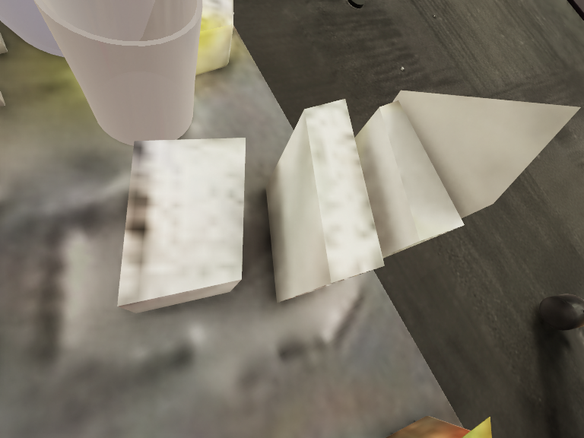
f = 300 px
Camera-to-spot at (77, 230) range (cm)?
19.6 centimeters
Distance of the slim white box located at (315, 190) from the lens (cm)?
14.7 centimeters
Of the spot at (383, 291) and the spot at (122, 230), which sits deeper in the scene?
The spot at (383, 291)
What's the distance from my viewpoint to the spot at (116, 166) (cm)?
21.7 centimeters
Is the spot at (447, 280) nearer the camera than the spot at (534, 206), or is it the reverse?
The spot at (447, 280)
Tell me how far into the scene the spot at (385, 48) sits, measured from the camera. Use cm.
61.2 centimeters
